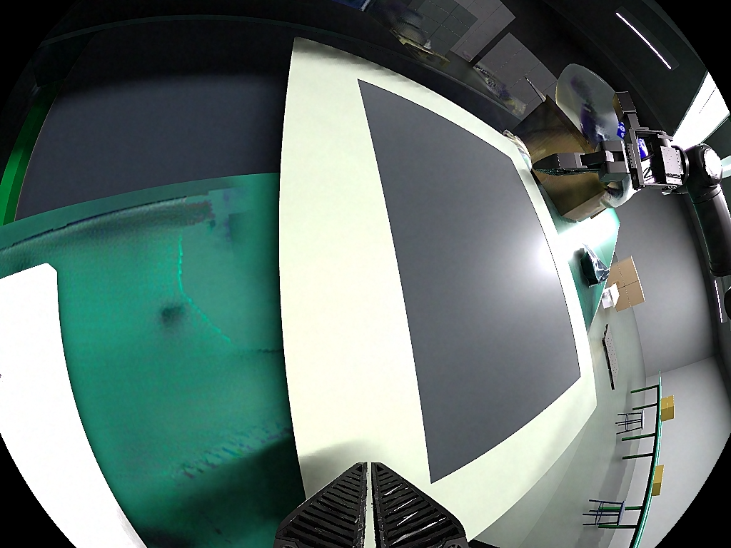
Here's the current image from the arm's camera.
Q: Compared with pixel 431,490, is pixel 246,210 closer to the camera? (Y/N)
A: N
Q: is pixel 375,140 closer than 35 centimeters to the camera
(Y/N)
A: Y
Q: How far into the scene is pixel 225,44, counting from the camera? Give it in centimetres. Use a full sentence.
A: Seen from the camera, pixel 225,44 lies at a depth of 25.6 centimeters.
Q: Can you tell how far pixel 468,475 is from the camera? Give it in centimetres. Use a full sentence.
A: Pixel 468,475 sits 15.2 centimeters from the camera.
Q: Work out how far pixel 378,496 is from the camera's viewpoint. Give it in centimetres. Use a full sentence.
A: Relative to the camera, pixel 378,496 sits at a depth of 7.6 centimeters.
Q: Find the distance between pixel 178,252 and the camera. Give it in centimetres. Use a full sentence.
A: From where the picture was taken, pixel 178,252 is about 14.6 centimeters away.
